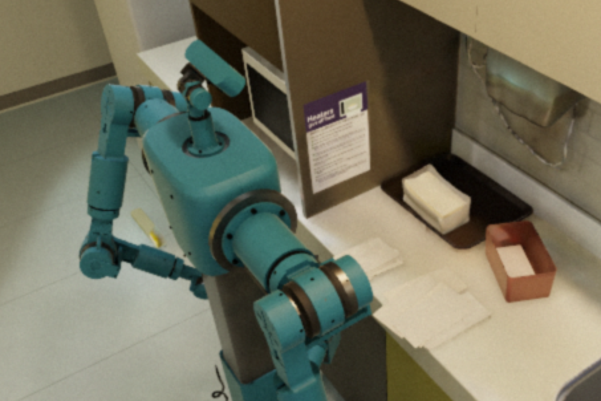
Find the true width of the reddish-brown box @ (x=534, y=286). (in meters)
0.15 m
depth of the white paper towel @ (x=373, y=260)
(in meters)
1.88 m
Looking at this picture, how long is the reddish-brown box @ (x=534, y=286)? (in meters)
0.23 m
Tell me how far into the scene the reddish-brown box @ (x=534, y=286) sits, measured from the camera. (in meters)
1.72 m
